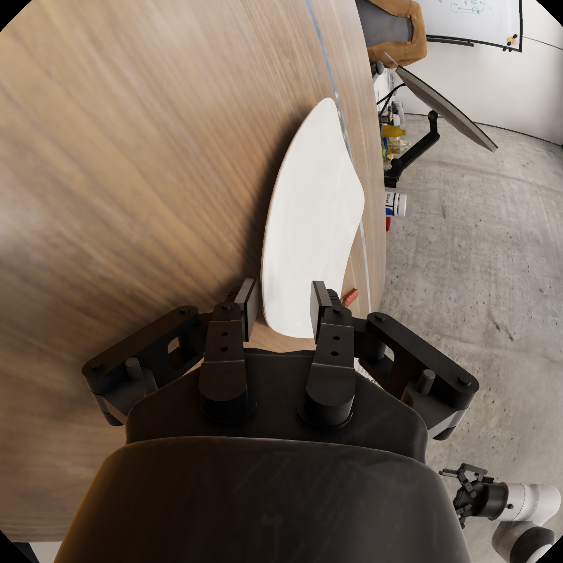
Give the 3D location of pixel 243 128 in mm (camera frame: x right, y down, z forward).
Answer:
(-24, -95, 142)

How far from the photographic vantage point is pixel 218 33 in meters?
0.098

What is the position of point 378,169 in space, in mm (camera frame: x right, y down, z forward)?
(227, -262, 544)

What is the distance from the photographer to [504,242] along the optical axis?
3.267 ft

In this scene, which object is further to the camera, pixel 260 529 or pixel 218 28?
pixel 218 28

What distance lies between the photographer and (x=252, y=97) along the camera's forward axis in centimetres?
14.0

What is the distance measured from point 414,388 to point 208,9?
0.208 metres

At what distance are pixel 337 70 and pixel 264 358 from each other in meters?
0.340

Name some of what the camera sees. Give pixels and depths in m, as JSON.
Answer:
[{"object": "white plate", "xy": [304, 229], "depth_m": 0.234}]

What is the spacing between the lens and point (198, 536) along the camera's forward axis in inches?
0.58

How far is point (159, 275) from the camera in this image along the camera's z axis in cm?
11.5

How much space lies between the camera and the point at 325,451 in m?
0.026

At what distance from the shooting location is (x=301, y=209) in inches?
8.71

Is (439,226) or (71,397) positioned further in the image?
(439,226)

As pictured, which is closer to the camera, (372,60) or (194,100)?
(194,100)

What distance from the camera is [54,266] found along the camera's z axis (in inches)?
2.72

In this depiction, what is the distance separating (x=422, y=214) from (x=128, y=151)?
4.806 feet

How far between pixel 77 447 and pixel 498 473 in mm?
1231
